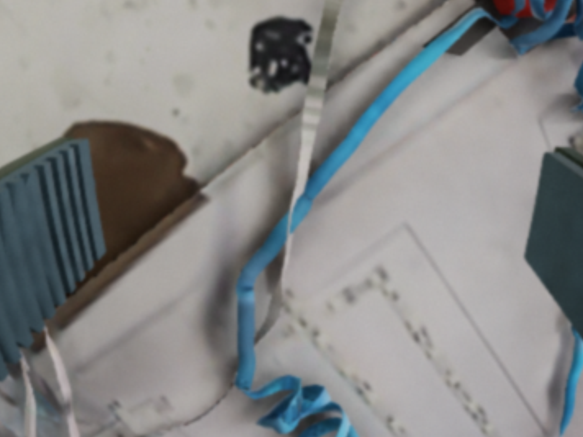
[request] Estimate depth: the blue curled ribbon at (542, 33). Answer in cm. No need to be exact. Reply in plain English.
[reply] The blue curled ribbon at (542, 33) sits 14 cm from the camera.
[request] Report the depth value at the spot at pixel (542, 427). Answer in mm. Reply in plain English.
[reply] The distance from the camera to the spot at pixel (542, 427) is 178 mm.
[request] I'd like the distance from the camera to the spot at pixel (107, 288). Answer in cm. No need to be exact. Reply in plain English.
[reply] In this image, the depth of the spot at pixel (107, 288) is roughly 16 cm.
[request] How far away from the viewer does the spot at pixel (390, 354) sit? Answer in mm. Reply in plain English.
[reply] From where the picture was taken, the spot at pixel (390, 354) is about 170 mm away.
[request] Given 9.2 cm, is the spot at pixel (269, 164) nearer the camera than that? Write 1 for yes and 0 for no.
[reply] 0
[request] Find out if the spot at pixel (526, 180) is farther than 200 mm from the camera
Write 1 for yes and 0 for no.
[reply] 0
